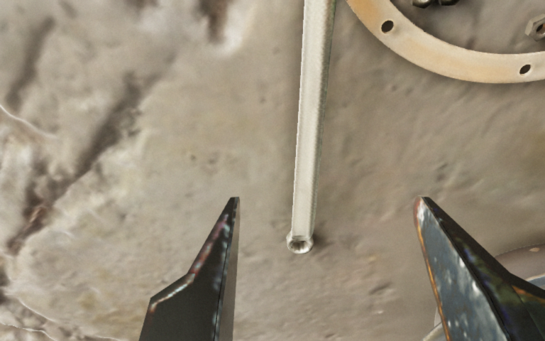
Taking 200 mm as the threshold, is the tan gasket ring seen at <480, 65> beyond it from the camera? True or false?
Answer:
false
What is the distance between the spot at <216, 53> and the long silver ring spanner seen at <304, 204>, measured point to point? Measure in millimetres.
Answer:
approximately 64 mm
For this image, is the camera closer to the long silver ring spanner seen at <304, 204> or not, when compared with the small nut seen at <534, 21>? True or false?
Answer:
false
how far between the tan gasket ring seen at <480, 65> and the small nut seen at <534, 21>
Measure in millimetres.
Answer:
approximately 19 mm
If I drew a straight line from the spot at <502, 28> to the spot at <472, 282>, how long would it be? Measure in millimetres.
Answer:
approximately 94 mm
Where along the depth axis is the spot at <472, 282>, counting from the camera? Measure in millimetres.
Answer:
approximately 70 mm
